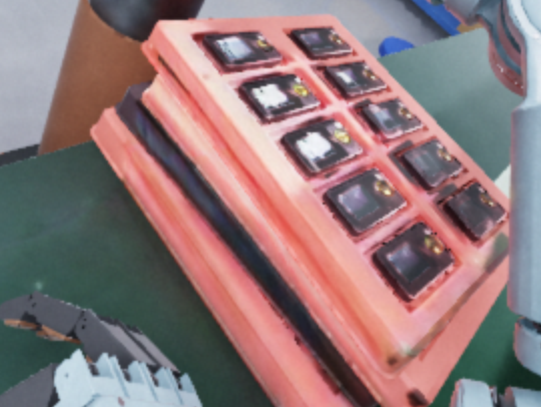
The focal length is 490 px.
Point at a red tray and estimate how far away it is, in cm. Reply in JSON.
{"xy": [335, 263], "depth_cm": 40.1}
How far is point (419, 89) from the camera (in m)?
1.028
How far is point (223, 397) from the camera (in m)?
0.424
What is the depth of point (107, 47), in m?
0.611
